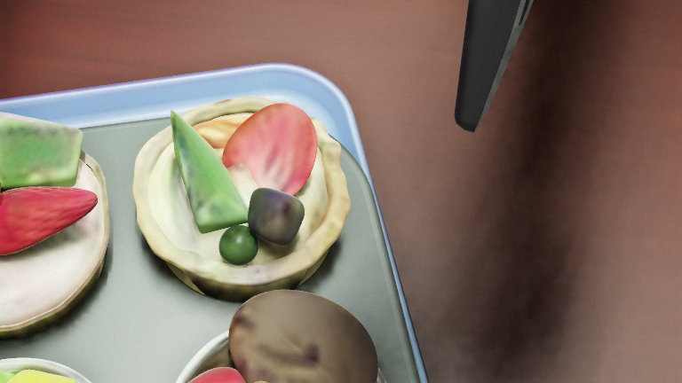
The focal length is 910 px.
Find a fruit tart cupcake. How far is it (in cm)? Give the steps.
Location: (205, 183)
Edge pixels: (136, 218), (346, 181)
Apparent size = √((346 - 136)² + (218 - 181)²) = 213 px
Actual size ≈ 7.3 cm
Distance = focal length · actual size / apparent size = 910 · 7.3 / 213 = 31.2 cm
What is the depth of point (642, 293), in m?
0.361
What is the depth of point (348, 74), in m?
0.410
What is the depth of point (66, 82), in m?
0.399
